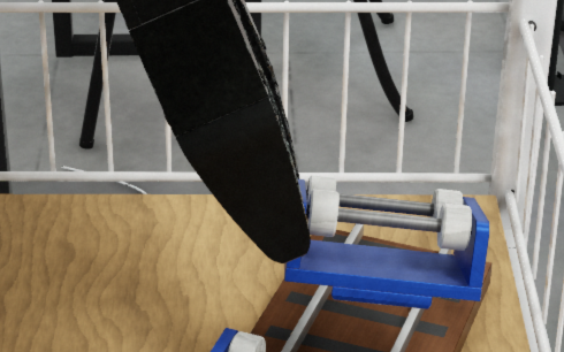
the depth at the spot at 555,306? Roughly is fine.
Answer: 206cm
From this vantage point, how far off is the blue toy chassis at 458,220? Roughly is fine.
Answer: 43cm
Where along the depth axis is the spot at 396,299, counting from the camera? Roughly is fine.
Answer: 43cm
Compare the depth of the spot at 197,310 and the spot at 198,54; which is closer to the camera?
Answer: the spot at 198,54
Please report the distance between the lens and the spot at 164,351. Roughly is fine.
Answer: 52cm
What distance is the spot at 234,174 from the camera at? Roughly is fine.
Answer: 41cm
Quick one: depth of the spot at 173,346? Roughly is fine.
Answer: 52cm
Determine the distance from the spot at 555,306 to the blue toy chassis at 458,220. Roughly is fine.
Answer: 167cm
